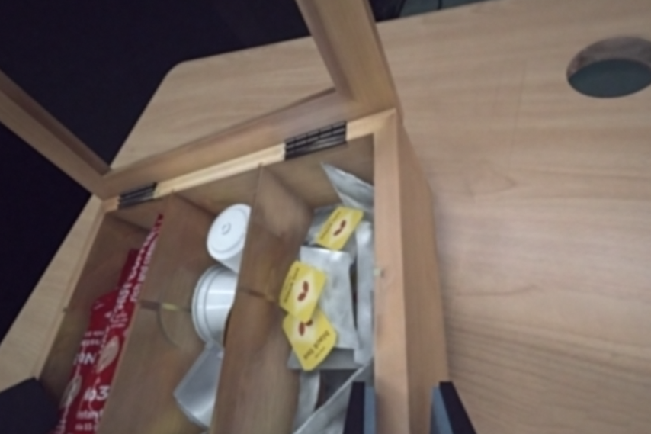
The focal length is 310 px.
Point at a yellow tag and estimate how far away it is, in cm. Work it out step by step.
Position in the image: (344, 218)
Edges: (326, 247), (351, 209)
Size in the image = sqrt((351 - 326)^2 + (247 - 209)^2) = 45 px
True size: about 2.5 cm
Distance from the camera = focal length * true size / size in the image = 310 * 2.5 / 45 = 17.2 cm
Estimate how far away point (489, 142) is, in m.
0.21
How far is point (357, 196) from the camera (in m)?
0.16
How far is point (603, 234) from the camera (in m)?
0.16
